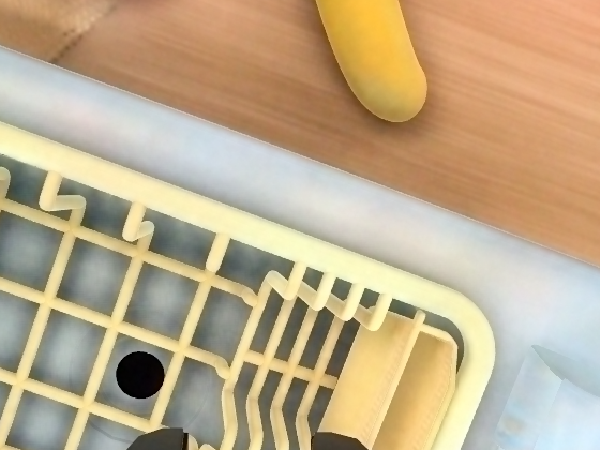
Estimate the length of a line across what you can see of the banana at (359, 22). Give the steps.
Actual size ≈ 2.6 cm
Endpoints: (327, 34), (400, 9)
Size in the image = √((400 − 327)² + (34 − 9)²) = 77 px
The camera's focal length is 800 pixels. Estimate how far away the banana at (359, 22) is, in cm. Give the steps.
Depth = focal length × actual size ÷ size in the image = 800 × 2.6 ÷ 77 = 27.0 cm
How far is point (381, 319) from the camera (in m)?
0.221
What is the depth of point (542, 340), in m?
0.230
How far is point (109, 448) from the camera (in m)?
0.288
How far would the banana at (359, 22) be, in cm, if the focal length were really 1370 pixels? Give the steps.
Depth = focal length × actual size ÷ size in the image = 1370 × 2.6 ÷ 77 = 46.3 cm
